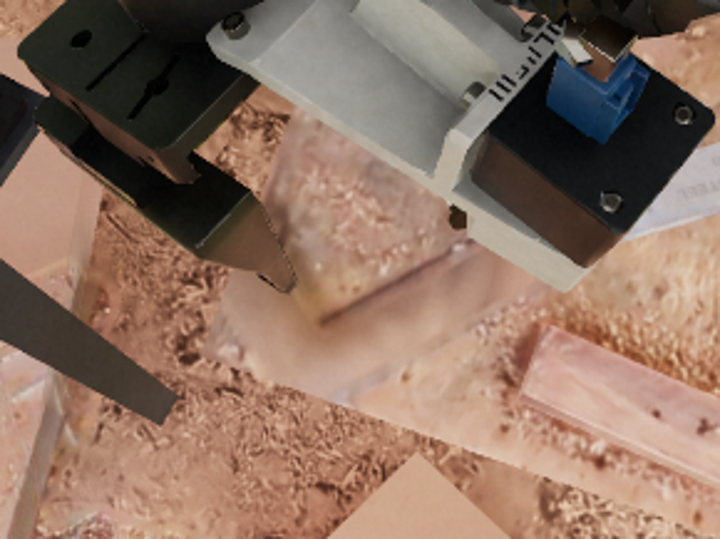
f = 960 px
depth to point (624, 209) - 16 cm
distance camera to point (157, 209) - 22 cm
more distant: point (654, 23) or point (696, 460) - point (696, 460)
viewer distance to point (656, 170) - 16 cm
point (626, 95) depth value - 15 cm
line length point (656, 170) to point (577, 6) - 3 cm
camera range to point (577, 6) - 15 cm
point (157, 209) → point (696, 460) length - 34 cm
